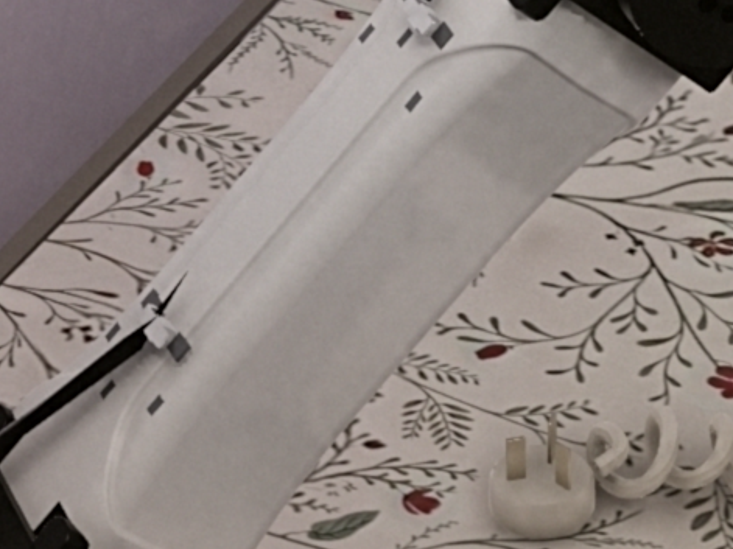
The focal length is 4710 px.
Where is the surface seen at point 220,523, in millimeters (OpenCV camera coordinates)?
(-37, 63, 1193)

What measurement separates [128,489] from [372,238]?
0.288 ft

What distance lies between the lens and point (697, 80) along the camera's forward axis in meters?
1.16

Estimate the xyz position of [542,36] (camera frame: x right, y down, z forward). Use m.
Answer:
(0.043, -0.058, 1.141)

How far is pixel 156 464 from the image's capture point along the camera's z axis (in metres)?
1.18

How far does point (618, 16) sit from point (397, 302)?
3.77 inches

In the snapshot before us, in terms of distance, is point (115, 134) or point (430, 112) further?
point (115, 134)

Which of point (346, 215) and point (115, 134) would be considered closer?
point (346, 215)

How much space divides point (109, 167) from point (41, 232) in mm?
43

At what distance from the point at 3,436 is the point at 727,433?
30.8cm

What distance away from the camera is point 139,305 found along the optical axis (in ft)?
3.94

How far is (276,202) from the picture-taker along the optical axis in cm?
117.5

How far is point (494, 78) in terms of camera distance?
114.8 cm

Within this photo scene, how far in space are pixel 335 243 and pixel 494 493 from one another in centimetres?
27.9

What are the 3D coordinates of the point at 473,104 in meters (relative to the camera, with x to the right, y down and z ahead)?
(0.026, -0.041, 1.152)

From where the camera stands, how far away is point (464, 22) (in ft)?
3.78

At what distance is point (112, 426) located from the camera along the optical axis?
1184 mm

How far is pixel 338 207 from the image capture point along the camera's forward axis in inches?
45.75

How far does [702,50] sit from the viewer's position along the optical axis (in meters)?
1.14

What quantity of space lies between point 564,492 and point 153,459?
0.27 meters
